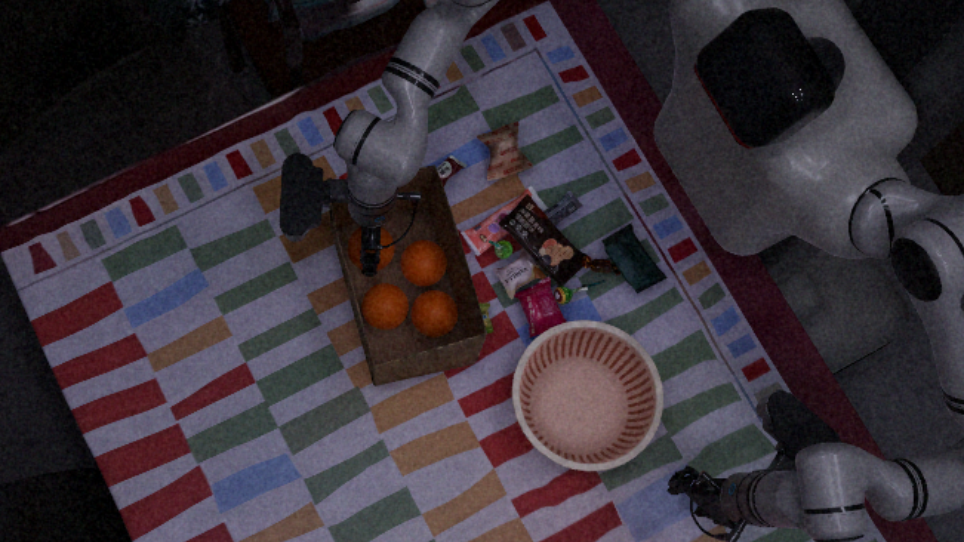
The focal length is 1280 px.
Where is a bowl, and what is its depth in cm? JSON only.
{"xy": [590, 391], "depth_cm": 170.3}
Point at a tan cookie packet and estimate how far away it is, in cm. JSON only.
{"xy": [505, 139], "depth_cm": 177.4}
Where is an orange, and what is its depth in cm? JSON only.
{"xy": [376, 313], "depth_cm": 165.9}
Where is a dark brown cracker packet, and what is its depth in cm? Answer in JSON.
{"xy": [533, 236], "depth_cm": 174.3}
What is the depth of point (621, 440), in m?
1.670
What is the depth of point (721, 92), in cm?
123.2
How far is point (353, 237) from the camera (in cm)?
165.9
